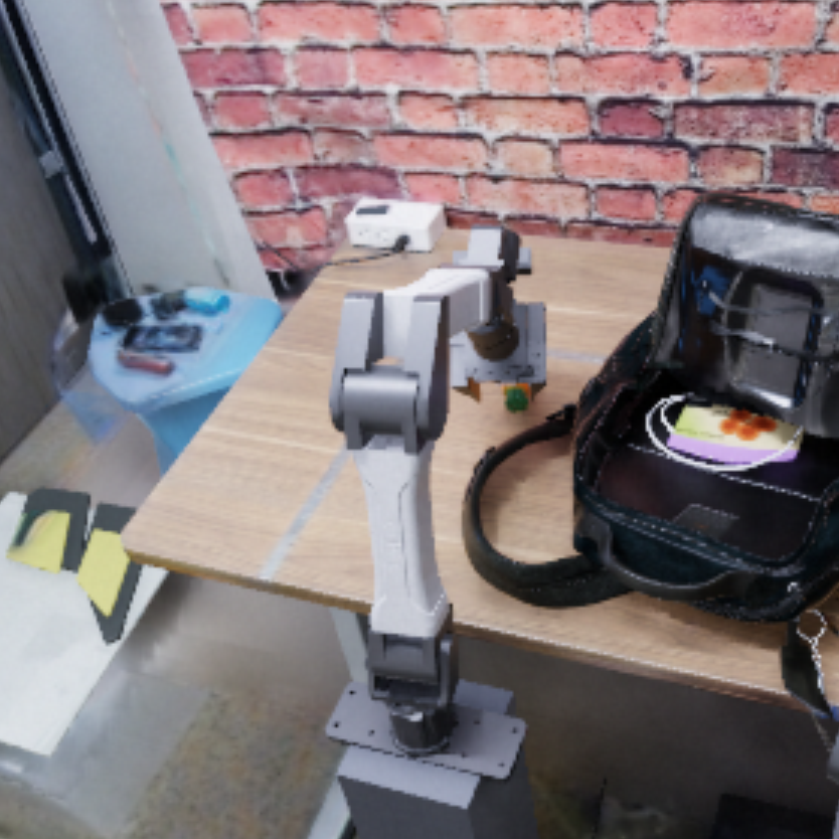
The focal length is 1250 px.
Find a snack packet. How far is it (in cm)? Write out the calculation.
Pixel: (695, 424)
Edges: (679, 421), (796, 453)
Size in the image = √((796 - 679)² + (453 - 421)²) = 121 px
Actual size ≈ 13.6 cm
Distance = focal length · actual size / size in the image = 1250 · 13.6 / 121 = 140.5 cm
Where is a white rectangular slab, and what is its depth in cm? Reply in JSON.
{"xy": [13, 635], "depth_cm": 239.8}
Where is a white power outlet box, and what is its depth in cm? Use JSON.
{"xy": [414, 221], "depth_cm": 189.9}
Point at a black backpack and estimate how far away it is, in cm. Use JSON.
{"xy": [783, 345], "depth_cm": 133.3}
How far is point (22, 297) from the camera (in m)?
3.06
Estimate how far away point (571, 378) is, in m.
1.65
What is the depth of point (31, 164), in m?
3.03
